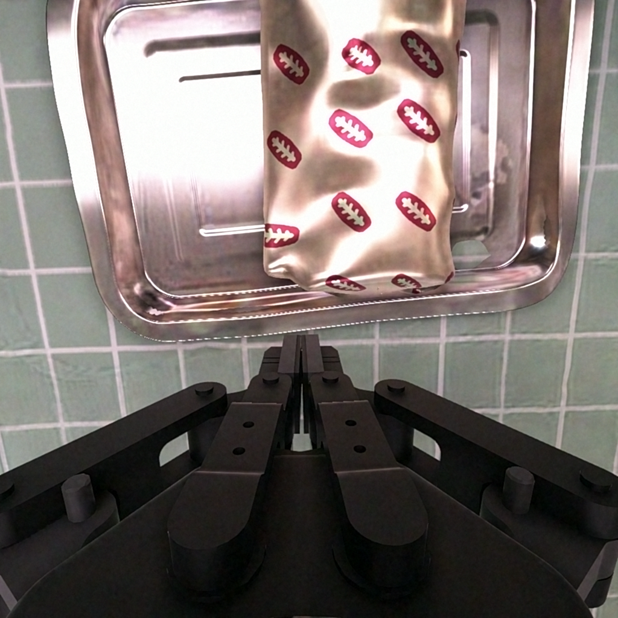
What is the distance between the foil package at [370, 81] and pixel [95, 525], measured point to point?
A: 31.9 centimetres B: 18.0 centimetres
B
What is the distance between pixel [598, 189] and pixel [74, 387], measured point to point?
A: 15.1 centimetres B: 7.0 centimetres C: 32.3 centimetres D: 69.1 centimetres
C
What is the distance between pixel [447, 535] and pixel [390, 45], measured point to point?
A: 10.5 centimetres B: 18.0 centimetres C: 31.0 centimetres
B
What is the distance between pixel [410, 230] and pixel [199, 8], measured point to point?
A: 15.2 centimetres B: 32.5 centimetres
A
Which one is farther, camera-wise: pixel [390, 45] or pixel [598, 189]?
A: pixel [598, 189] B: pixel [390, 45]
A
